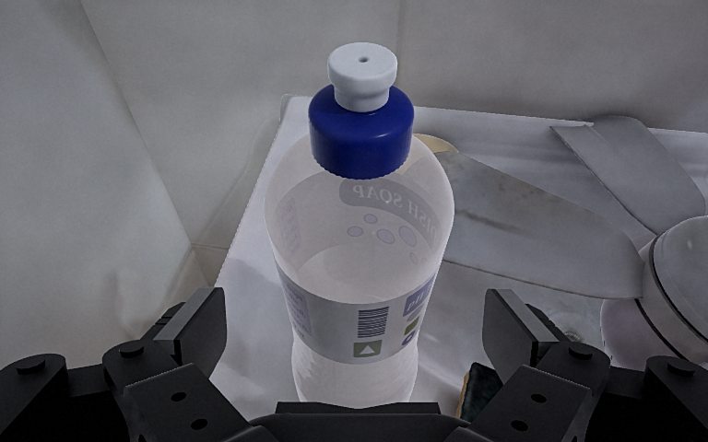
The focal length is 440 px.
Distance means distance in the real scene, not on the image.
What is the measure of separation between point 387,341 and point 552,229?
0.455 ft

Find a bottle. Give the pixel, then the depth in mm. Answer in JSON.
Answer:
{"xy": [363, 292], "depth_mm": 121}

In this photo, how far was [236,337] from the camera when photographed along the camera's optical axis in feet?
0.867

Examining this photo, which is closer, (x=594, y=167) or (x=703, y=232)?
(x=703, y=232)

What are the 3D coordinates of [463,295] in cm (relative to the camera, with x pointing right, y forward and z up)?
(9.1, 36.4, -6.2)

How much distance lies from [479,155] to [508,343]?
0.278 metres

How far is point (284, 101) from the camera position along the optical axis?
0.384 meters

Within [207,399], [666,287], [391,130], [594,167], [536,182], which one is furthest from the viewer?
[536,182]

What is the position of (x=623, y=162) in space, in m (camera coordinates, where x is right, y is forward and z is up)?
(0.195, 0.317, 0.042)

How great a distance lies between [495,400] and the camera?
0.075 m

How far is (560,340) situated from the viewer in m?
0.115

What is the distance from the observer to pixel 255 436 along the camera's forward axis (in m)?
0.062

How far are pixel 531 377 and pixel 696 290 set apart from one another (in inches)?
7.22

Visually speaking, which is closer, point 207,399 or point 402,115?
point 207,399

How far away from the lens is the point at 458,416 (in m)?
0.228

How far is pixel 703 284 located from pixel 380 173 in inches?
7.59

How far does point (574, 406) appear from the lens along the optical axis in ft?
0.240

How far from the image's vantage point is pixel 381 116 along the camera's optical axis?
104 millimetres
